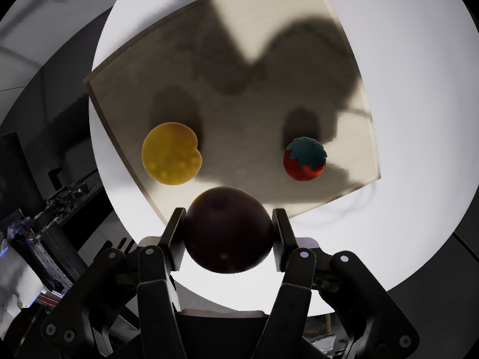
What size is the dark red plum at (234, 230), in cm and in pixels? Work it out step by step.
Physical size ≈ 4.9 cm
Edge pixels: (182, 230), (273, 230)
Size in the image = 273 - 182 = 91 px
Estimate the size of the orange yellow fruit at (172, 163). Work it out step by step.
Physical size ≈ 5.9 cm
Edge pixels: (163, 123), (178, 185)
Size in the image = sqrt((178 - 163)^2 + (185 - 123)^2) = 64 px
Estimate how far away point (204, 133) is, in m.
0.203
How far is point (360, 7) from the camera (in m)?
0.168
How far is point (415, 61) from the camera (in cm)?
19.1
